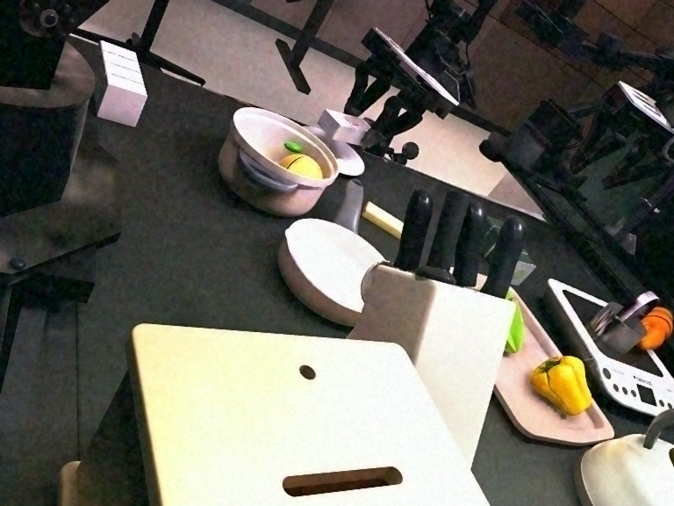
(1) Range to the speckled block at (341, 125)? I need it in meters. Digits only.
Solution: 0.703
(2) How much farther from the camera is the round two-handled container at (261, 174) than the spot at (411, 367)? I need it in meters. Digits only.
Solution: 0.223
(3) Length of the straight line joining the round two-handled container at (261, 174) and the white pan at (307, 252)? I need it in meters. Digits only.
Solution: 0.084
